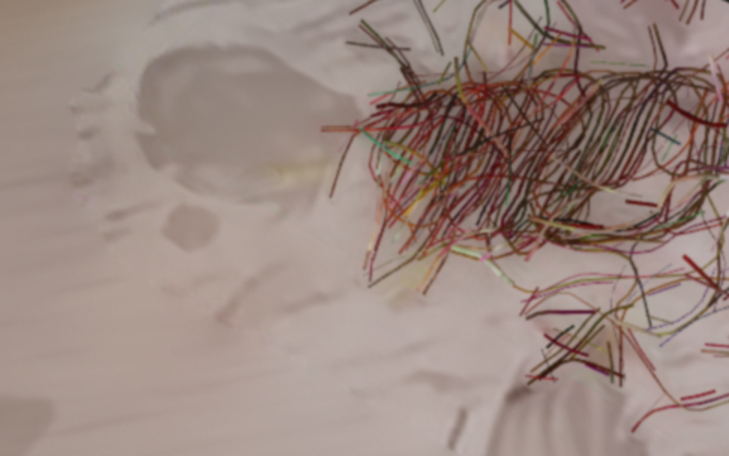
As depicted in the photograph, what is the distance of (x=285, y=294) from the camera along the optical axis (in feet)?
2.09

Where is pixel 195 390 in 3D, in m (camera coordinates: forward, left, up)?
(0.631, 0.049, -0.047)

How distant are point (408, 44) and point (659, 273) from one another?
100 mm

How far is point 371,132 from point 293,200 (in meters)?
0.03

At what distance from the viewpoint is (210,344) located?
63.3 cm

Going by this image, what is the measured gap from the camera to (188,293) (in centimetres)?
63.5

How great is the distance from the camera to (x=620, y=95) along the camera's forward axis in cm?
64.4

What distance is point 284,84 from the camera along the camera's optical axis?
0.64 metres

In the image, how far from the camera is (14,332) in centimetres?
63.2

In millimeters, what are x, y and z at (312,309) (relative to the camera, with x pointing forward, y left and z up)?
(635, 15, -24)

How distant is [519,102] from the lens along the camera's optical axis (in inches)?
25.40

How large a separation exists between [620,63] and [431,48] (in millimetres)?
56

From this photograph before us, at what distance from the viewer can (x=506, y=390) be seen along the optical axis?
0.63 meters

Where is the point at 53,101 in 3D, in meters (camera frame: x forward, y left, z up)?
(0.642, 0.092, 0.037)

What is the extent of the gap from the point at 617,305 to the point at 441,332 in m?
0.05

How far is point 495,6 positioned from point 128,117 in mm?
114

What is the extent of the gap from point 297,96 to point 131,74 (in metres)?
0.05

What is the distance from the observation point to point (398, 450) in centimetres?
63.0
